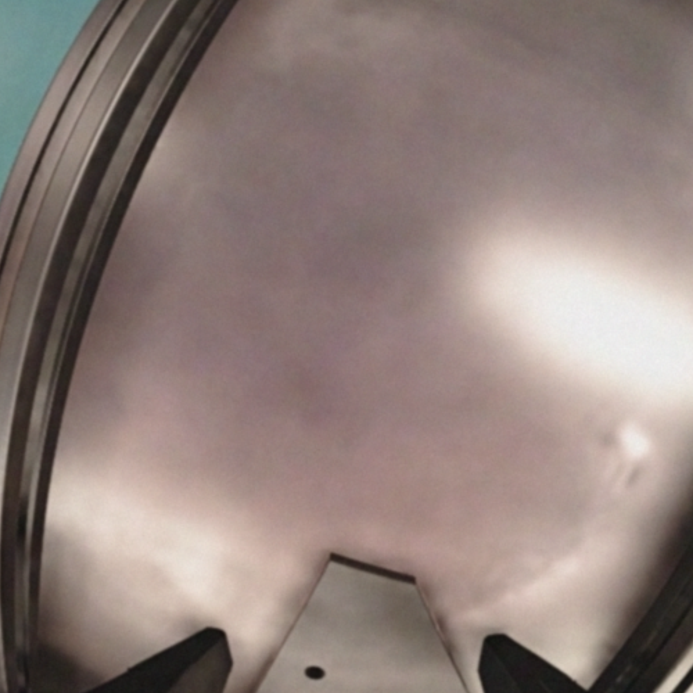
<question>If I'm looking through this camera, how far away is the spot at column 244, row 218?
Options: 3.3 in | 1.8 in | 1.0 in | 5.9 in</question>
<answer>3.3 in</answer>
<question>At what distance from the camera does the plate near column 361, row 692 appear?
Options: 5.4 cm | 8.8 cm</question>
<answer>8.8 cm</answer>
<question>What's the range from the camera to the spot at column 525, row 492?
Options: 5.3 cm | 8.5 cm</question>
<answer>8.5 cm</answer>
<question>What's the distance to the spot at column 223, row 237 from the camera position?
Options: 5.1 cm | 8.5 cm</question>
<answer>8.5 cm</answer>
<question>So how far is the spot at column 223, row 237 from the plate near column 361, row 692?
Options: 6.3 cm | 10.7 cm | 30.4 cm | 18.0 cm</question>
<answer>10.7 cm</answer>
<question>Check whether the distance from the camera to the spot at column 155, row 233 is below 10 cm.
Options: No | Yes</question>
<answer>Yes</answer>
